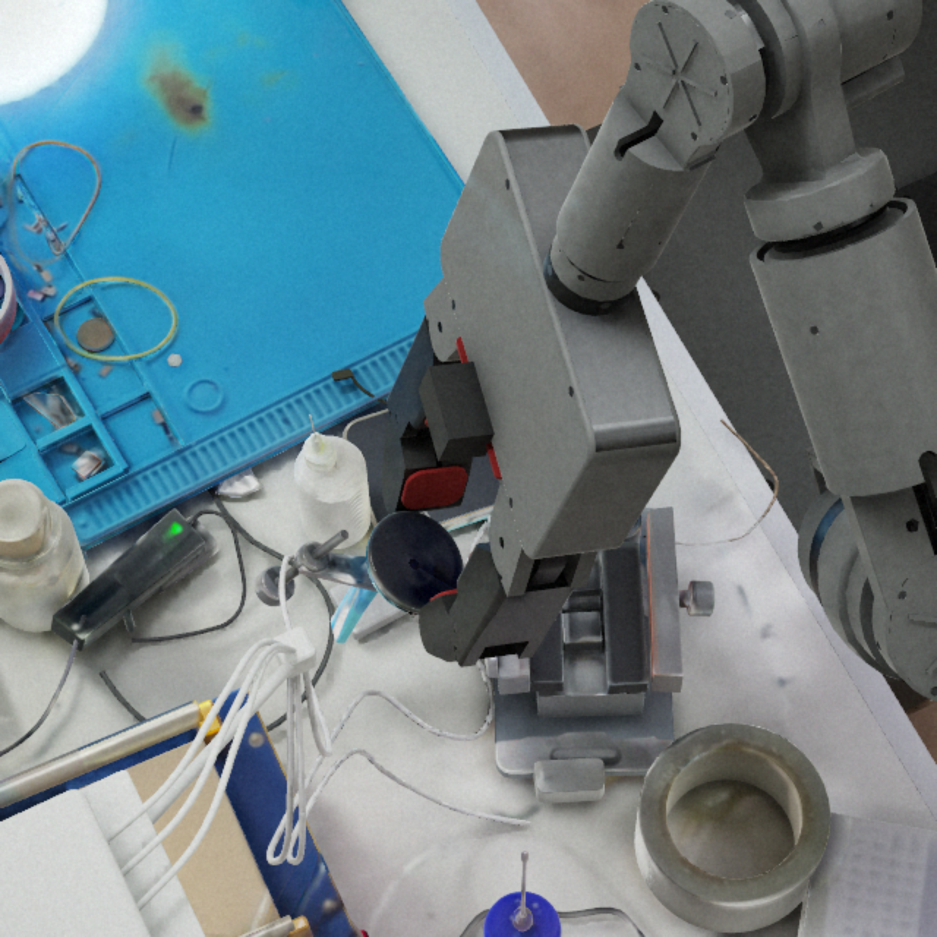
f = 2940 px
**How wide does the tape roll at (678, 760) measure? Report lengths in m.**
0.11 meters.

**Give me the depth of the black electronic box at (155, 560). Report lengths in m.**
1.70 meters.

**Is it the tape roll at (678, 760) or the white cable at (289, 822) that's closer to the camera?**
The white cable.

